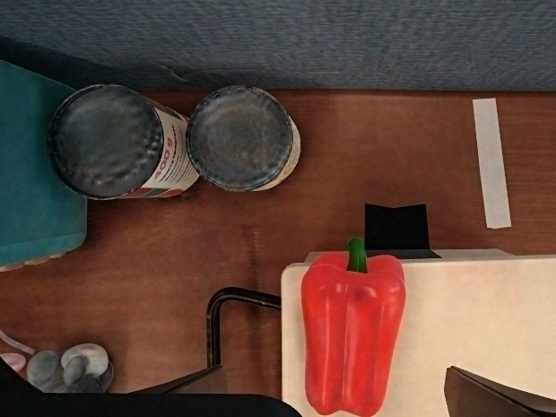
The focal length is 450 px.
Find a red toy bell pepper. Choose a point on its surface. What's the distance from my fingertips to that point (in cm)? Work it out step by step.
Where the fingertips would meet: at (335, 376), depth: about 15.1 cm
Red toy bell pepper: at (343, 353), depth: about 17.6 cm
Ahead = object depth - fingertip depth = 17.6 - 15.1 = 2.5 cm
Right of the fingertips: about 0.3 cm
Down from the fingertips: about 0.3 cm
Straight-line distance = sqrt(ahead^2 + right^2 + down^2) = sqrt(2.5^2 + 0.3^2 + 0.3^2) = 2.5 cm
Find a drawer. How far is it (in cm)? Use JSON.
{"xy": [257, 300], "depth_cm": 27.5}
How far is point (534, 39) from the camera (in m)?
0.22
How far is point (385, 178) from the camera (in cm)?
32.4
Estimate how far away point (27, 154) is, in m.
0.24
